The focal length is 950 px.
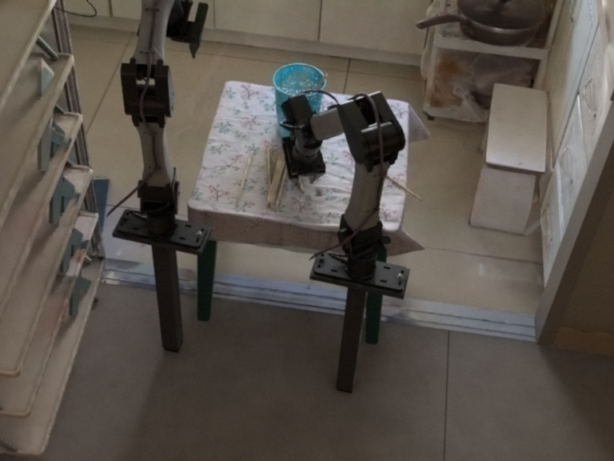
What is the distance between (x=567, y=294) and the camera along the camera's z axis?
7.740 feet

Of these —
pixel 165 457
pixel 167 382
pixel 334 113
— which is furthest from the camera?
pixel 167 382

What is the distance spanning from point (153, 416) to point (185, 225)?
1.658 feet

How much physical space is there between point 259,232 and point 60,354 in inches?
21.60

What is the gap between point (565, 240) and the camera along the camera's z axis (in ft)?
7.651

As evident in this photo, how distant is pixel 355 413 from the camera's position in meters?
2.348

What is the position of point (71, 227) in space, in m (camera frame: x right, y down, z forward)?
(-0.514, -0.006, 2.065)

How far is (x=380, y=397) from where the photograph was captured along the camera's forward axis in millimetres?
2384

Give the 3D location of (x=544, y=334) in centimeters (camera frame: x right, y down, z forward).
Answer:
(62.2, 27.2, 248.3)

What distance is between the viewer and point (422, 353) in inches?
97.79

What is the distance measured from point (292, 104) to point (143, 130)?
1.160 ft

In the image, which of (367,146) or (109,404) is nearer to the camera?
(367,146)

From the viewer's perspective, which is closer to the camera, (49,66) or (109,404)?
(49,66)

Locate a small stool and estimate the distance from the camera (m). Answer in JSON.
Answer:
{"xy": [519, 118], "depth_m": 2.755}

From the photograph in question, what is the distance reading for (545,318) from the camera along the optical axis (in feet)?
8.032

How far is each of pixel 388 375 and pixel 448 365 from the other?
16.1 cm

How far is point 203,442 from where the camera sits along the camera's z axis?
7.450 feet

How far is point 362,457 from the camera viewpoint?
89.18 inches
